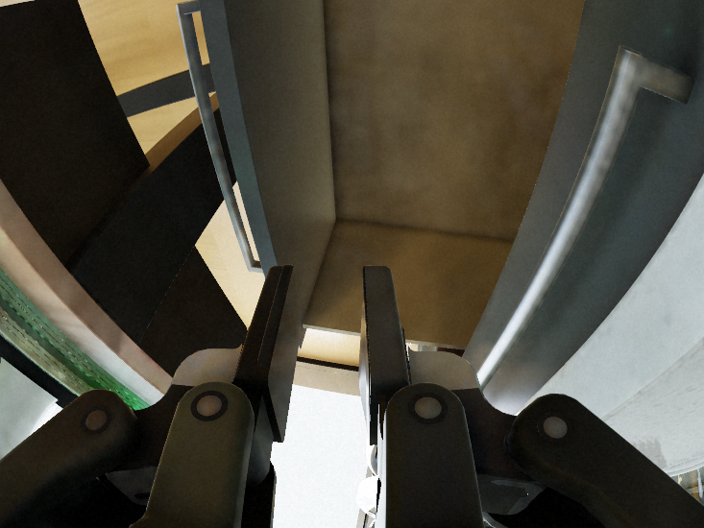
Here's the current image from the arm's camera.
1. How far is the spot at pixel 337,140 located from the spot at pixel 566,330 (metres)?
Best guess: 0.499 m.
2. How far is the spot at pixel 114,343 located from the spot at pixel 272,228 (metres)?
Best guess: 0.203 m.
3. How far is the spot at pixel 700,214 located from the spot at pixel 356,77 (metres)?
Best guess: 0.515 m.
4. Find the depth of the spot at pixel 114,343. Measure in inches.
It's about 9.5 in away.
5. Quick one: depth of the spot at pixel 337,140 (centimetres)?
58.8 cm from the camera.
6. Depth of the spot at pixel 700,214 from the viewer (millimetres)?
The depth is 67 mm.
